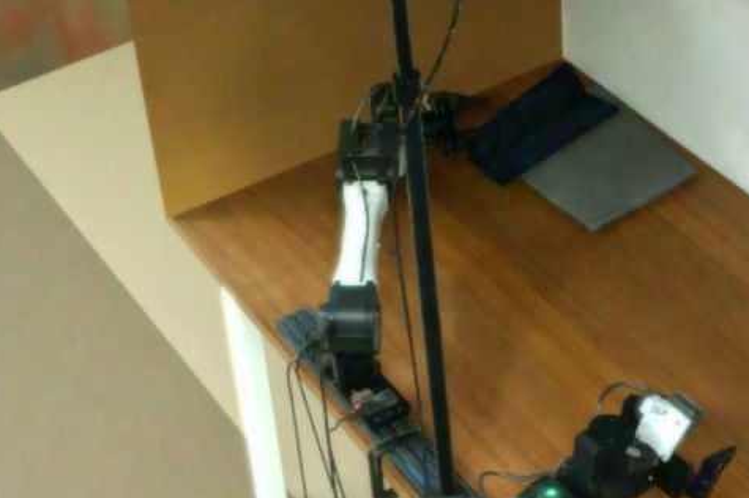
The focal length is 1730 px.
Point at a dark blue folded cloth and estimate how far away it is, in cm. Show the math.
Location: (549, 106)
Edge pixels: (516, 97), (556, 151)
Size in the image = √((556 - 516)² + (151 - 97)²) = 67 px
Physical size ≈ 12.1 cm
Depth = focal length × physical size / size in the image = 1730 × 12.1 / 67 = 312.4 cm
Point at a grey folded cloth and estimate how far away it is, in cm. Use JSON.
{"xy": [618, 159], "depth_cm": 292.3}
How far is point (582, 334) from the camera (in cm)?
260.4
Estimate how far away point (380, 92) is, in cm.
289.7
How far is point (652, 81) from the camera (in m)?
2.98
